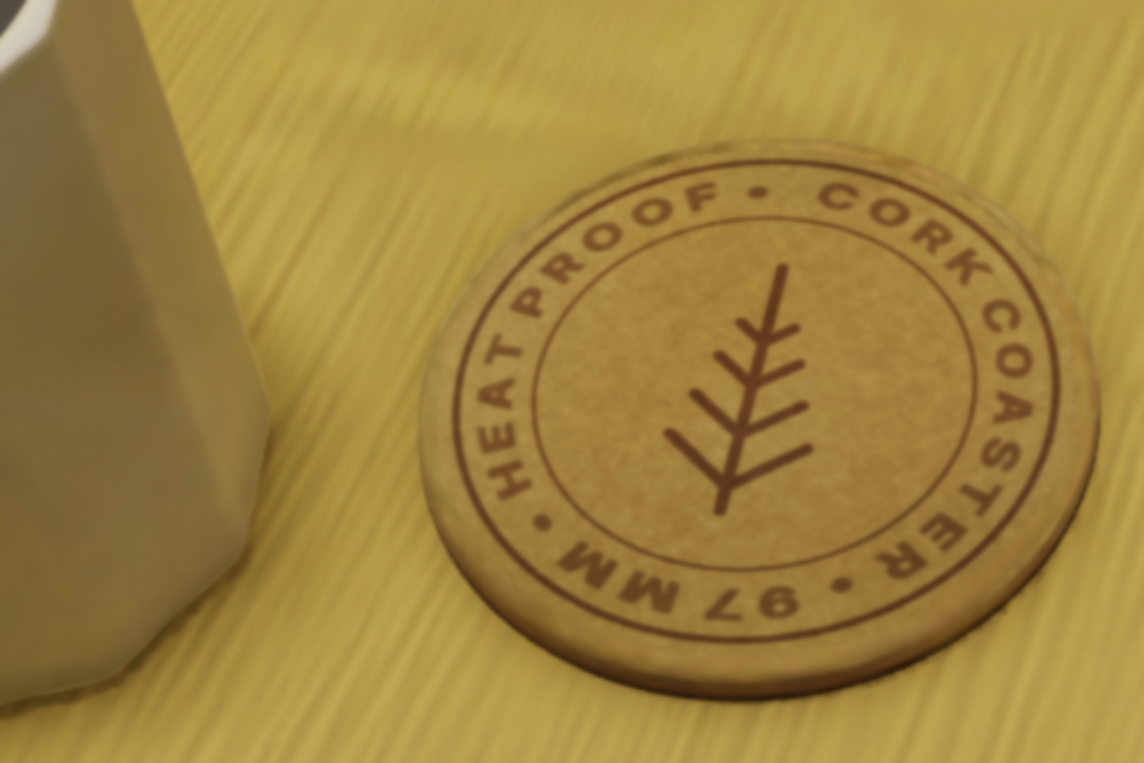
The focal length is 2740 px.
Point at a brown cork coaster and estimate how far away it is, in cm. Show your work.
Location: (856, 349)
Opposite edges: (417, 419), (1100, 419)
Apparent size = 1100 - 417 = 683 px
True size ≈ 9.7 cm
Depth = focal length × true size / apparent size = 2740 × 9.7 / 683 = 38.9 cm
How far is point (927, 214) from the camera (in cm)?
40.7
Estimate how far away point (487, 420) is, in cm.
39.4
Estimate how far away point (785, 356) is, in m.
0.394
